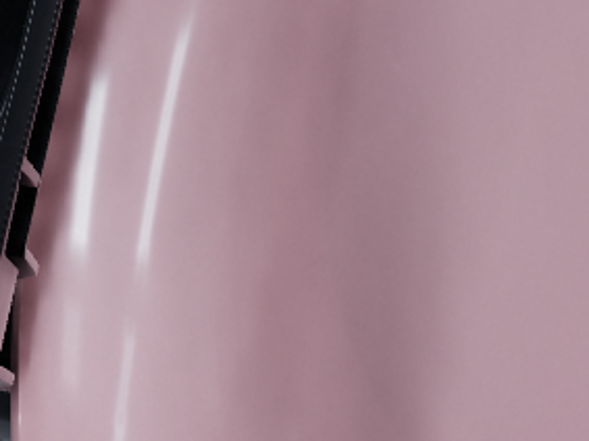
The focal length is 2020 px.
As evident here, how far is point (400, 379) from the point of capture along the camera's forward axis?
0.226 meters

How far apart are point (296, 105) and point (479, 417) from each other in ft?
0.231

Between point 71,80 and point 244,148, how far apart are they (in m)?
0.028

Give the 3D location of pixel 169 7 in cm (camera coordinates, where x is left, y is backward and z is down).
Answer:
(1.8, -28.7, -3.0)

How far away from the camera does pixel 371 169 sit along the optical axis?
0.800 ft

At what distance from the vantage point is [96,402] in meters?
0.266

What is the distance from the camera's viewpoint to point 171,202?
10.98 inches

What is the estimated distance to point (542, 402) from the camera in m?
0.200

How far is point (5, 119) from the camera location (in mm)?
221

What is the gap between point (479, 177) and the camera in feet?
0.724

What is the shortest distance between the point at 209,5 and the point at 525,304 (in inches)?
3.73

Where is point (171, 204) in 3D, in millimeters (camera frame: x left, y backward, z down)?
(17, -279, -2)

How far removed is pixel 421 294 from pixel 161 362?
0.053 metres

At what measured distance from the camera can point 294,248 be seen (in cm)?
25.7

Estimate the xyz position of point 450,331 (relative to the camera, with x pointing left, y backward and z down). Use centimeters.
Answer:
(-1.7, -21.9, 1.2)

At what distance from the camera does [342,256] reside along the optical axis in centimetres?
24.5
